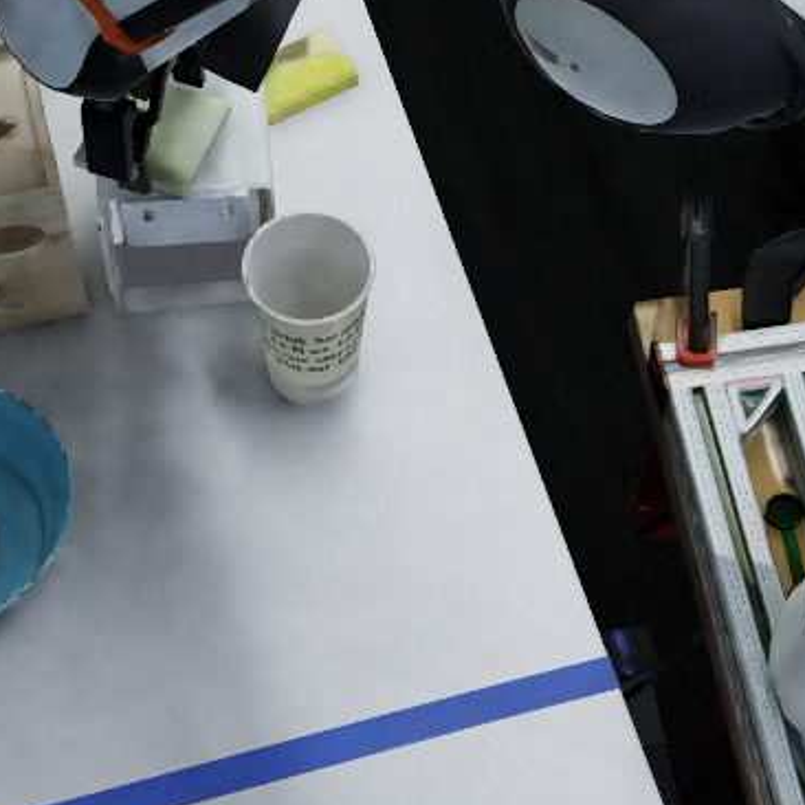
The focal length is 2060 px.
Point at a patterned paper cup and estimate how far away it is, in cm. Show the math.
Position in the image: (306, 315)
Opposite edges: (252, 306), (366, 306)
Size in the image = 366 - 252 = 114 px
Real size ≈ 7.4 cm
Depth = focal length · real size / size in the image = 2060 · 7.4 / 114 = 133.7 cm
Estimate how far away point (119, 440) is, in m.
1.396
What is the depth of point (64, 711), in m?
1.297
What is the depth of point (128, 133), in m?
1.229
